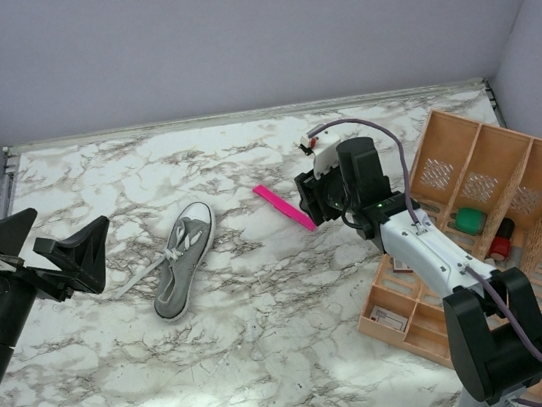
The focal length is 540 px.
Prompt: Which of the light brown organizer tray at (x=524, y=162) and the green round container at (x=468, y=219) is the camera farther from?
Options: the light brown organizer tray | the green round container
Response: the green round container

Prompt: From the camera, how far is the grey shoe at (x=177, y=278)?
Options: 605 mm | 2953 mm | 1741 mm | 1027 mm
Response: 1027 mm

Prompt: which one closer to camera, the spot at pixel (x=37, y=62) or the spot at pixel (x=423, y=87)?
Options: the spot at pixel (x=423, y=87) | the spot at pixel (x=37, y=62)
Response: the spot at pixel (x=37, y=62)

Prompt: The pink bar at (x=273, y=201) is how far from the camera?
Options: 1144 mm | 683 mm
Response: 1144 mm

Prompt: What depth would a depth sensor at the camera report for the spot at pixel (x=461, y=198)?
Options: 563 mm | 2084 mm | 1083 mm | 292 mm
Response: 1083 mm

